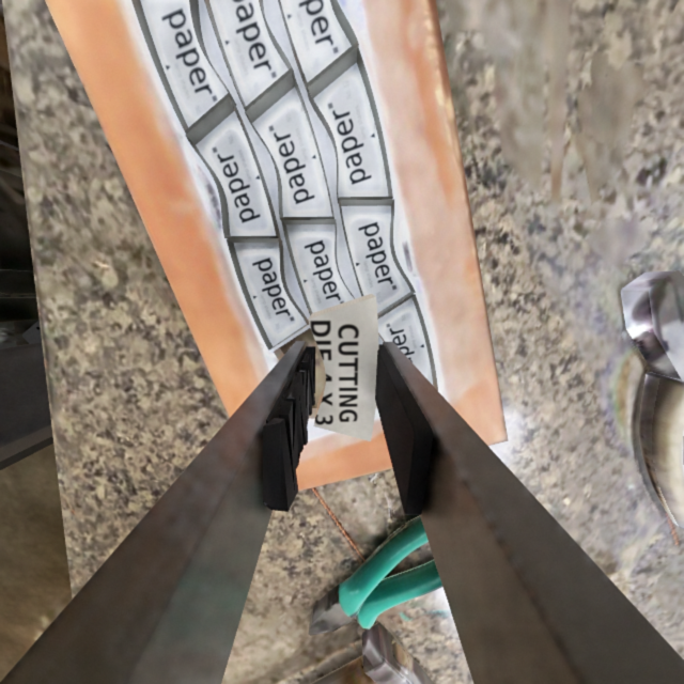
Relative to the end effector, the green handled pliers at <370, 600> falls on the right.
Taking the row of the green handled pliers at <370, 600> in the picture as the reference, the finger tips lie above it.
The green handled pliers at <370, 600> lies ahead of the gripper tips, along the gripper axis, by 24 mm.
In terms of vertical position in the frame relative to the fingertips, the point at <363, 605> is further down.
